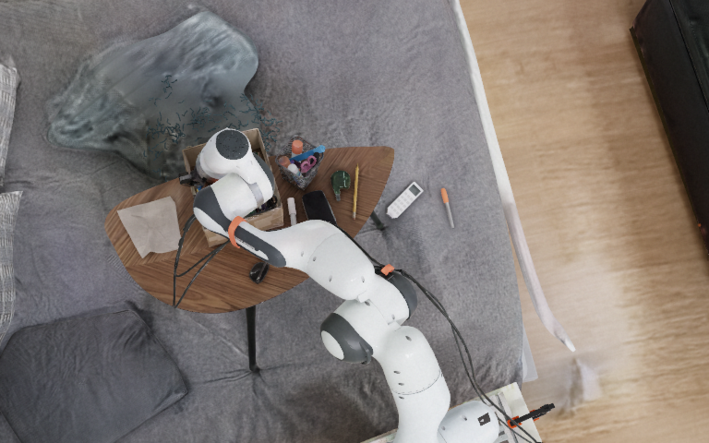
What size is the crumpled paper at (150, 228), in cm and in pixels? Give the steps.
Real size ≈ 12.5 cm
Opposite edges: (129, 234), (177, 221)
Size in the image = √((177 − 129)² + (234 − 221)²) = 50 px
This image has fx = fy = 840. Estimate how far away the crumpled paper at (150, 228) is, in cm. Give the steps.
Depth = focal length × real size / size in the image = 840 × 12.5 / 50 = 210.0 cm
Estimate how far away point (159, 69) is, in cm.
272.7
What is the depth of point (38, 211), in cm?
258.4
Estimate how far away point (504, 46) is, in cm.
340.0
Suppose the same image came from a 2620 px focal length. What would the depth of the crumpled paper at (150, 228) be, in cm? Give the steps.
Depth = focal length × real size / size in the image = 2620 × 12.5 / 50 = 655.0 cm
